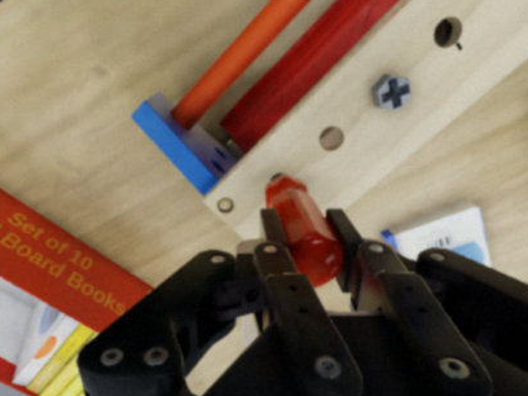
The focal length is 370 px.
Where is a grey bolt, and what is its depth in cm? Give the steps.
Pixel: (387, 86)
Edge pixels: (371, 89), (411, 95)
Span in pixels = √((411 − 371)² + (95 − 89)²) = 40 px
Physical span ≈ 2.1 cm
Distance from the camera = focal length × physical span ÷ span in pixels = 370 × 2.1 ÷ 40 = 19.4 cm
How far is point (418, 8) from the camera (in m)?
0.192
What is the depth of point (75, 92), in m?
0.320
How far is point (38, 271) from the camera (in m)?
0.312
